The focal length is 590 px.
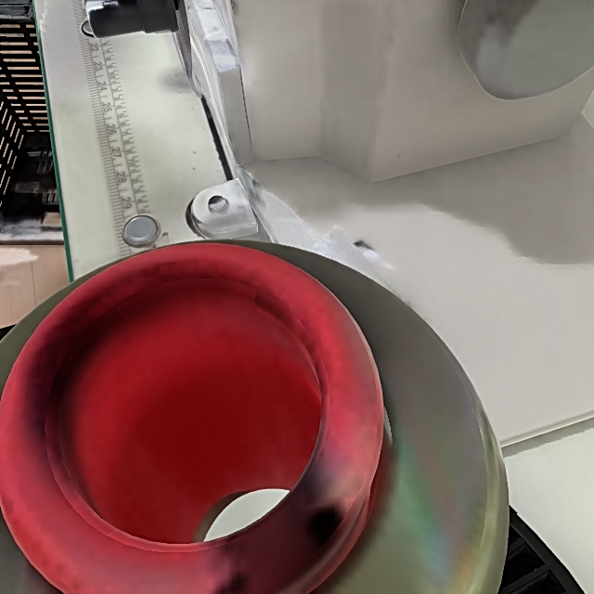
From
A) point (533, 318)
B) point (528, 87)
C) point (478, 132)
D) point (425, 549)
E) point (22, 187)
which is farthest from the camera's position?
point (22, 187)

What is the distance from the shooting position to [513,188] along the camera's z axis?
40.7cm

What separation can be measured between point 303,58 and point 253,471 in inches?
11.06

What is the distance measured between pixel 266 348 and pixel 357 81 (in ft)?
1.036

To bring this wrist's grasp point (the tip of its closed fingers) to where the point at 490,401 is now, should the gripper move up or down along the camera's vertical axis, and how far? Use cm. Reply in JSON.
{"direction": "down", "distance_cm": 3.4}

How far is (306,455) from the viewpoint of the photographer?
10.3cm

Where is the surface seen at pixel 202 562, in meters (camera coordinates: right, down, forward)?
(-0.006, 0.018, 0.039)

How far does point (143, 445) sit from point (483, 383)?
0.292 metres

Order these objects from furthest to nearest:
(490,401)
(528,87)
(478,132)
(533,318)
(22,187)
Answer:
(22,187) → (478,132) → (533,318) → (490,401) → (528,87)

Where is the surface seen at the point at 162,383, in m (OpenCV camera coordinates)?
(-0.015, 0.010, 0.067)

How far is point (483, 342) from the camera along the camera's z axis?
34.9cm

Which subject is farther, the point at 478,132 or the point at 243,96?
the point at 478,132

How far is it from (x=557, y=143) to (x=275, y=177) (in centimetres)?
20.8

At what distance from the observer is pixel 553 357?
344mm

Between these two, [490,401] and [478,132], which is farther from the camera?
[478,132]

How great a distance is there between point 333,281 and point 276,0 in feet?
0.978

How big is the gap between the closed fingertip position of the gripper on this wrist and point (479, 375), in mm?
255

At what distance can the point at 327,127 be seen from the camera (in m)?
0.393

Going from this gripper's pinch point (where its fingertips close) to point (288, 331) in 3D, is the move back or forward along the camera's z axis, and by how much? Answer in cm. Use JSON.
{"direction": "back", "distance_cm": 5.9}

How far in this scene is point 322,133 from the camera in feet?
1.314

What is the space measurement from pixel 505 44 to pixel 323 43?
0.358 feet

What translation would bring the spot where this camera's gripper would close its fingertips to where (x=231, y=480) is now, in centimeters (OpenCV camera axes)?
(-0.8, 1.7, 2.3)

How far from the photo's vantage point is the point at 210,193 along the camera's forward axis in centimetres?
41.3

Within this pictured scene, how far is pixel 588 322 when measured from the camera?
14.00 inches

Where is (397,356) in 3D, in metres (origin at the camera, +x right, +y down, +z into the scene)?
(0.009, 0.006, 0.055)

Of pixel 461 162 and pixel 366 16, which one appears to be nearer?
pixel 366 16

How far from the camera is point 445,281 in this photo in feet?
1.213
